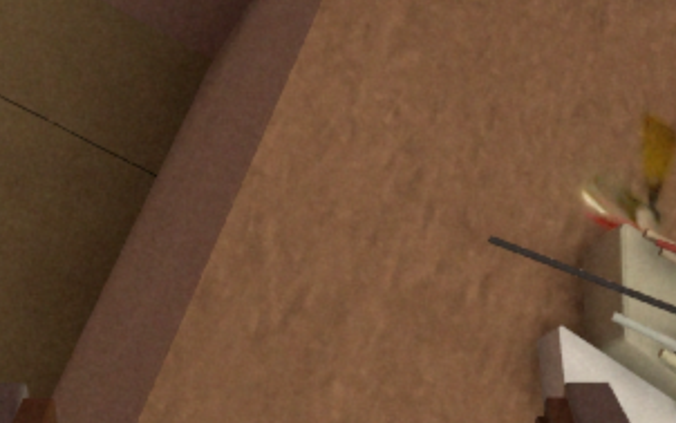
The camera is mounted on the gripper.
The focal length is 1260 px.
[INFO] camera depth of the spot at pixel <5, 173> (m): 1.3
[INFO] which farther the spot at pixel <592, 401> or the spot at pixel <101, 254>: spot at pixel <101, 254>
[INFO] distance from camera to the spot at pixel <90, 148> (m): 1.4
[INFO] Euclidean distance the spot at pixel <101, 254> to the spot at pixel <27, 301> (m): 0.1
